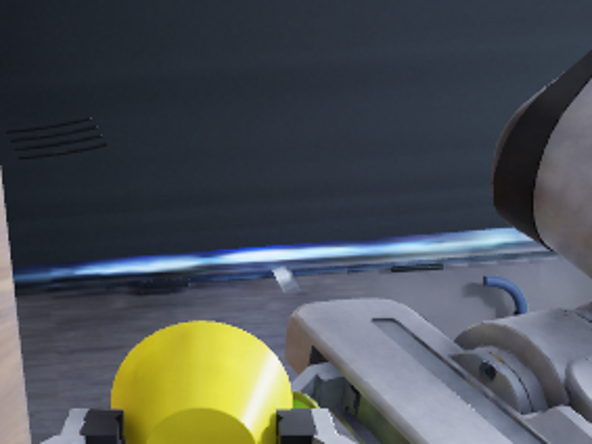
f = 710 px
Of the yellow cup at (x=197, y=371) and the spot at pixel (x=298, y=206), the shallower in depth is the yellow cup at (x=197, y=371).
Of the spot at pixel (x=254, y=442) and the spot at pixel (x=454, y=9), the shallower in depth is the spot at pixel (x=254, y=442).
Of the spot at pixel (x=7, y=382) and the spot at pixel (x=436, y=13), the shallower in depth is the spot at pixel (x=7, y=382).
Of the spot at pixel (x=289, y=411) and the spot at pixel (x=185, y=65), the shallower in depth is the spot at pixel (x=289, y=411).
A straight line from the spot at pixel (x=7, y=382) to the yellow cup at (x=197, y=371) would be 48 cm long.
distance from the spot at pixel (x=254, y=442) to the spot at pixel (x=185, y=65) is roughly 161 cm
